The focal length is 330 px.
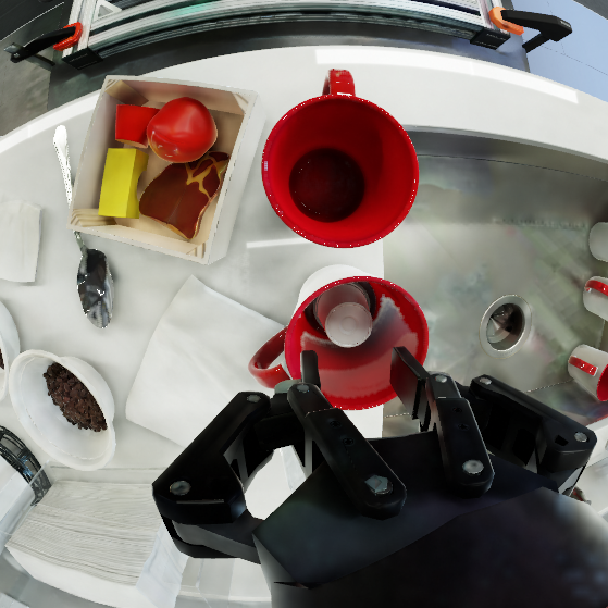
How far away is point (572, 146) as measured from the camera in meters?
0.256

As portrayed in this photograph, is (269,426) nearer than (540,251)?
Yes

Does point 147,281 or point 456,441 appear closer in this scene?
point 456,441

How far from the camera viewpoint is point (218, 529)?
2.56 inches

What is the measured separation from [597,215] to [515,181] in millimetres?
230

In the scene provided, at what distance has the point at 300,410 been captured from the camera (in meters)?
0.104

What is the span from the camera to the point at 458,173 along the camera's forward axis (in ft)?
1.392

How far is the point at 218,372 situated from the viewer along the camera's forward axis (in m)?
0.299

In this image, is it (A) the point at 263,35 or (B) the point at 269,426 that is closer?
(B) the point at 269,426

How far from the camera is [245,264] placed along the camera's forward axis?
0.288m

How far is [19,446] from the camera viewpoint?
346mm

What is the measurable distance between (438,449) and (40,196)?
40.2 cm

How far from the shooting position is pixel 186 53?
10.49 inches

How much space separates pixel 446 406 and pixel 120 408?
0.357 metres

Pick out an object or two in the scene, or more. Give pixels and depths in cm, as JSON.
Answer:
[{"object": "red white mug", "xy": [340, 178], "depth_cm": 26.6}, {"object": "yellow block", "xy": [122, 201], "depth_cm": 23.8}, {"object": "brown toy steak", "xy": [161, 197], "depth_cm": 25.6}]

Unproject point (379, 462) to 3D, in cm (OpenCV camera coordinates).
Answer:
(1.9, 3.9, 7.2)

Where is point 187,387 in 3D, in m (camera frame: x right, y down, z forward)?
(-0.116, 0.083, 0.305)

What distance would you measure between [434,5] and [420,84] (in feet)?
0.367
